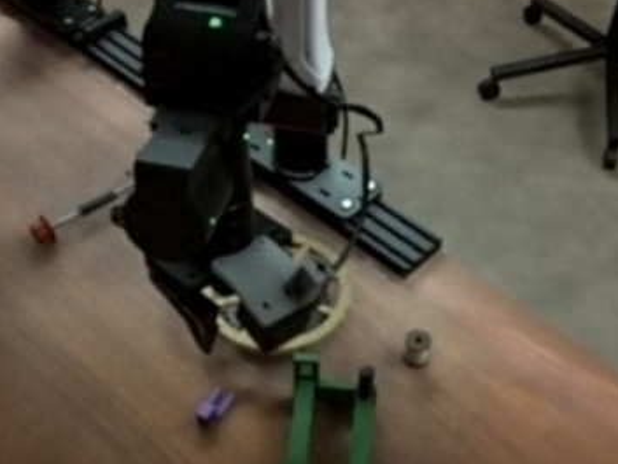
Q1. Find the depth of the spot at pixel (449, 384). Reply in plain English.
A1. 34 in from the camera.

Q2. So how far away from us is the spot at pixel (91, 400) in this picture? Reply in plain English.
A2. It's about 33 in away.

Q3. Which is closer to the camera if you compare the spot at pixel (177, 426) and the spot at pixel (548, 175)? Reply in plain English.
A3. The spot at pixel (177, 426), it seems.

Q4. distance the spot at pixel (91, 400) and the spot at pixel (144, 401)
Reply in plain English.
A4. Around 2 in.

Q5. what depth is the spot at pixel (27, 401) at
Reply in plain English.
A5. 33 in.

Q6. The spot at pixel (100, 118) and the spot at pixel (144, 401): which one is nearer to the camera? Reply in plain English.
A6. The spot at pixel (144, 401) is in front.

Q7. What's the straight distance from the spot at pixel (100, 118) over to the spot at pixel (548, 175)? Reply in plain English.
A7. Close to 51 in.

